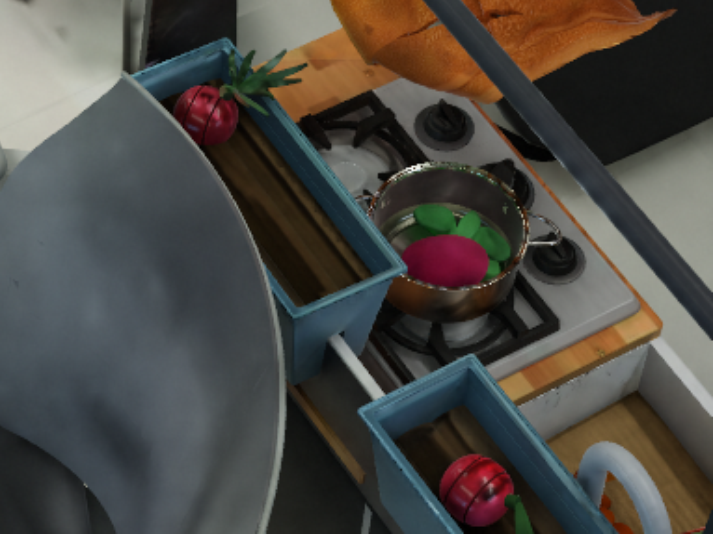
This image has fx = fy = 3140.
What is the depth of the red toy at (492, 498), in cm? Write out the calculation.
True size ≈ 4.5 cm
Endpoints: (467, 524), (511, 480)
Size in pixels = √((511 − 467)² + (524 − 480)²) = 62 px
Depth = focal length × true size / size in pixels = 3140 × 4.5 / 62 = 227.9 cm
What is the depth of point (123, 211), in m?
2.42
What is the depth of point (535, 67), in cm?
241.3
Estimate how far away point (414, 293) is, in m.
2.45
